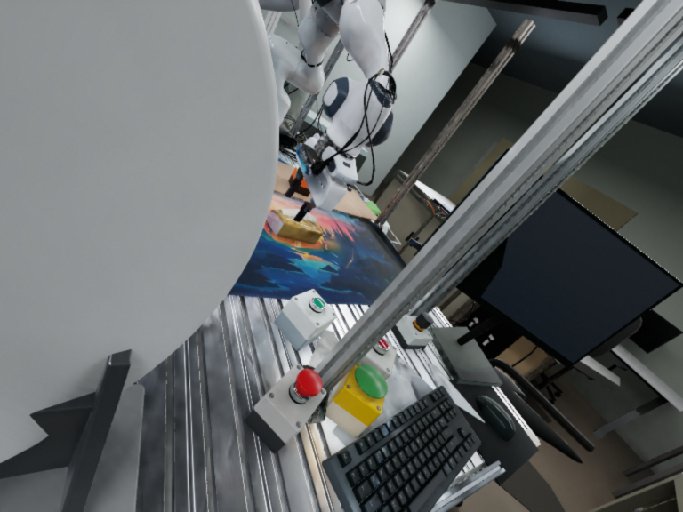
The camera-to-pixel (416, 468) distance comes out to 45.3 centimetres.
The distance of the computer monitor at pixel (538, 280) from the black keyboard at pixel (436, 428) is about 46.6 centimetres.
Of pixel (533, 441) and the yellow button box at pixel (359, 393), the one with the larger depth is pixel (533, 441).
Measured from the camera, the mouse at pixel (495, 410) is 69.5 centimetres away.
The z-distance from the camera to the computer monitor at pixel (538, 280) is 75.1 centimetres.
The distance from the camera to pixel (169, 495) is 30.0 centimetres.
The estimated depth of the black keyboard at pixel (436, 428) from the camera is 53.9 centimetres.
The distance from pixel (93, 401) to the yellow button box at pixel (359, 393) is 31.8 centimetres.
